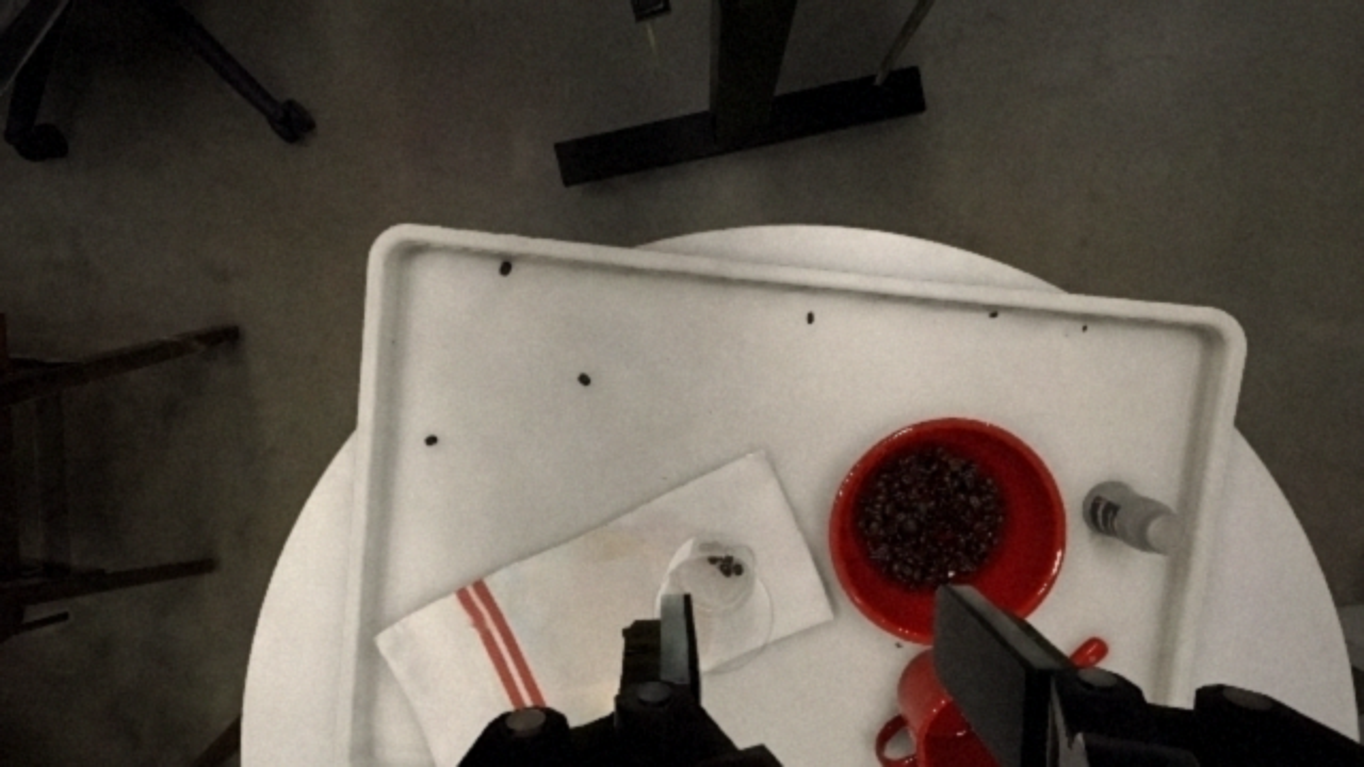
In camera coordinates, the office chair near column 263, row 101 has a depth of 47.0 inches.
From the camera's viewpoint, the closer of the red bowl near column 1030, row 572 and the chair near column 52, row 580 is the red bowl.
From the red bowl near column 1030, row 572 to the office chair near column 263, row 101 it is 51.4 inches.
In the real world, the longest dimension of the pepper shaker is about 2.9 inches.
